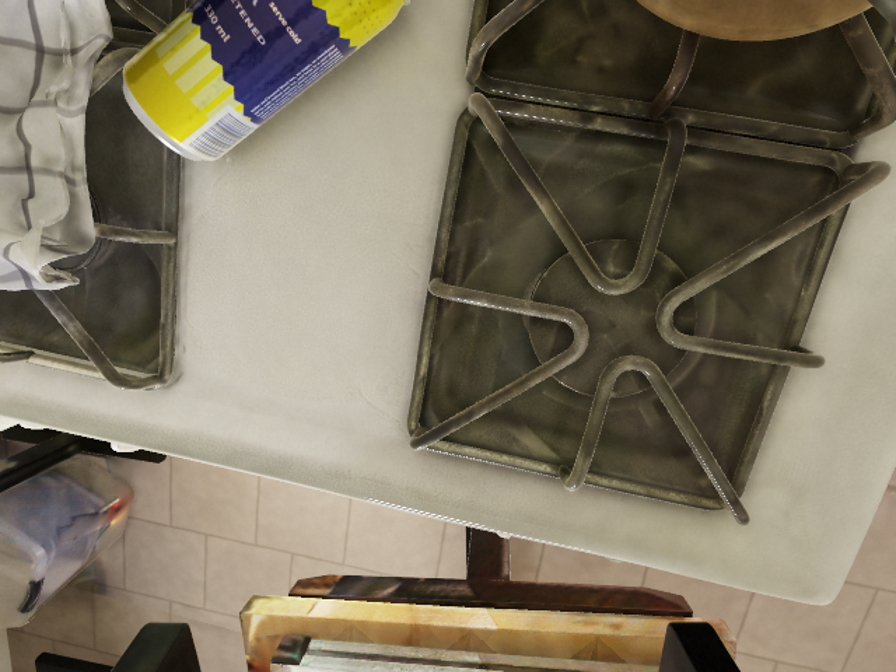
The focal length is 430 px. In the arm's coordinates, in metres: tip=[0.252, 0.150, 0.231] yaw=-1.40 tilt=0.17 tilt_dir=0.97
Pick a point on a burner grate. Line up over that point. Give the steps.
Burner grate: at (864, 177)
Going straight down, the gripper lands at: (480, 354)
Offset right in the image ≈ 0.182 m
Offset up in the image ≈ 0.105 m
Image right, in the arm's axes = (cos(yaw), sin(yaw)) = (cos(-1.40), sin(-1.40)) = (0.170, -0.985)
Image up, in the arm's axes = (-sin(yaw), cos(yaw)) = (0.985, 0.170)
Move = offset right · image right + offset up · image up = 0.182 · (0.170, -0.985) + 0.105 · (0.985, 0.170) = (0.134, -0.161) m
Target = tip + move = (0.252, 0.150) + (0.134, -0.161) = (0.386, -0.011) m
Distance to move = √(0.134² + (-0.161)²) = 0.209 m
Lined up to begin with (within 0.02 m)? 0.209 ≥ 0.02, so no
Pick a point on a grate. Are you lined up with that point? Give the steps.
Grate: at (868, 55)
Going straight down, the gripper lands at: (480, 354)
Offset right in the image ≈ 0.174 m
Offset up in the image ≈ 0.157 m
Image right, in the arm's axes = (cos(yaw), sin(yaw)) = (cos(-1.40), sin(-1.40)) = (0.170, -0.985)
Image up, in the arm's axes = (-sin(yaw), cos(yaw)) = (0.985, 0.170)
Move = offset right · image right + offset up · image up = 0.174 · (0.170, -0.985) + 0.157 · (0.985, 0.170) = (0.184, -0.145) m
Target = tip + move = (0.252, 0.150) + (0.184, -0.145) = (0.436, 0.005) m
Distance to move = √(0.184² + (-0.145)²) = 0.234 m
Lined up (within 0.02 m)? 0.234 ≥ 0.02, so no
